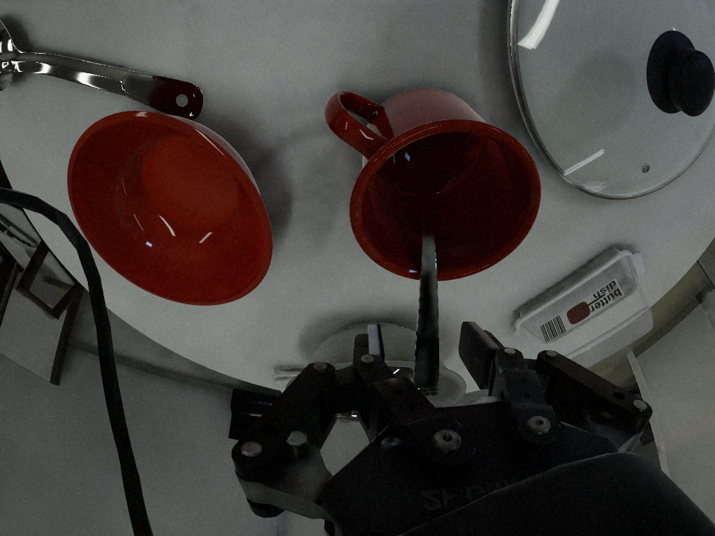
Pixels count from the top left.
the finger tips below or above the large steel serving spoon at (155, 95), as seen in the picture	below
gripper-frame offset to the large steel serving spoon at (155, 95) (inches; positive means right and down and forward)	(-6.7, -6.1, +0.9)
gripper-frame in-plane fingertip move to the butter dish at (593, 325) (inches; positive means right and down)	(+7.8, +1.3)
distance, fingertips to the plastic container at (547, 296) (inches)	8.6
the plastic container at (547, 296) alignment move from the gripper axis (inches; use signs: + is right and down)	(+6.9, +0.8)
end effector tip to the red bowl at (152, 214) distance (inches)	9.2
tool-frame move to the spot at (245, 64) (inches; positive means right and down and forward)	(-4.0, -6.4, +0.8)
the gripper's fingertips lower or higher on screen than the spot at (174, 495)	higher
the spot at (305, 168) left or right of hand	left
